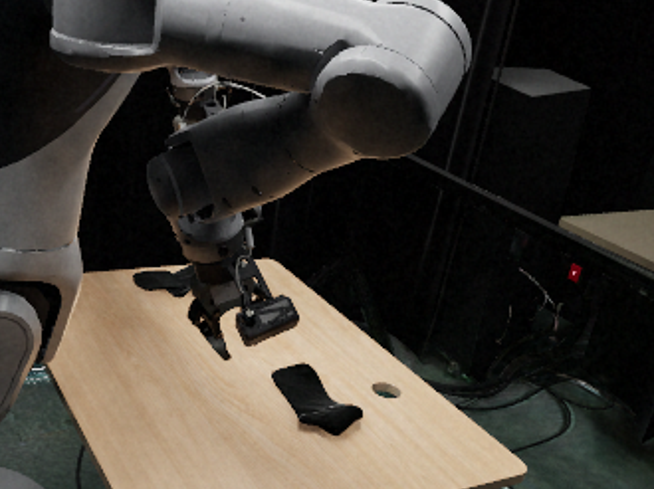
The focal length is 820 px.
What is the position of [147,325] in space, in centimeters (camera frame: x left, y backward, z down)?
(32.2, -143.8, 14.6)

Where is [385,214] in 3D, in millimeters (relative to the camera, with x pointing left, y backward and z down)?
(-198, -2909, -103)

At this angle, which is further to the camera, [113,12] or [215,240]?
[215,240]

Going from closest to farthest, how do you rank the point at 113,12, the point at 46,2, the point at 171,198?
1. the point at 113,12
2. the point at 46,2
3. the point at 171,198

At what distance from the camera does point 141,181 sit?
2.569 meters

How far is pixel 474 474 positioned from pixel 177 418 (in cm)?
43.6

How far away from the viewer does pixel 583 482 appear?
7.808 feet

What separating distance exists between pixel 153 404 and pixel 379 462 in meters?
0.343

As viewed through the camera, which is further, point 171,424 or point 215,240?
point 171,424

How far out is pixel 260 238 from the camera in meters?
2.799

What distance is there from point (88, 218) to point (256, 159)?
190.6cm

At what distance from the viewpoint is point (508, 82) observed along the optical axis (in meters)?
2.627

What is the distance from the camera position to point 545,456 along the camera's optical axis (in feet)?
8.087

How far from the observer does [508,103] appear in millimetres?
2541

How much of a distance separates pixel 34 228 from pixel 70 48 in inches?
11.99

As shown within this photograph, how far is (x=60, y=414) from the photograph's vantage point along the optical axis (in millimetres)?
2183

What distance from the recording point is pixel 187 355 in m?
1.365
